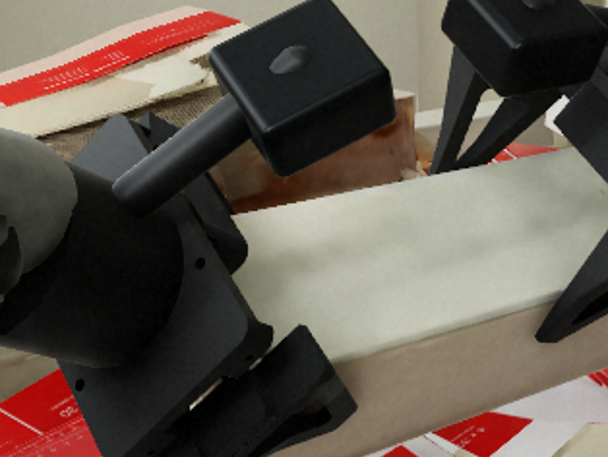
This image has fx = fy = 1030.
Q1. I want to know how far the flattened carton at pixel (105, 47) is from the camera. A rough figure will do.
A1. 107 centimetres

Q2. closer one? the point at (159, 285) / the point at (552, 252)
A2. the point at (159, 285)

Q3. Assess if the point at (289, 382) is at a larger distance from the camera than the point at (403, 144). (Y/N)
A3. N

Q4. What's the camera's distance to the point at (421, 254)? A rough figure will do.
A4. 41 centimetres

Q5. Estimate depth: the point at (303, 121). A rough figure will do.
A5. 29 centimetres

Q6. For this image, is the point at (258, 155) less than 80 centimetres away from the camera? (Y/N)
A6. N

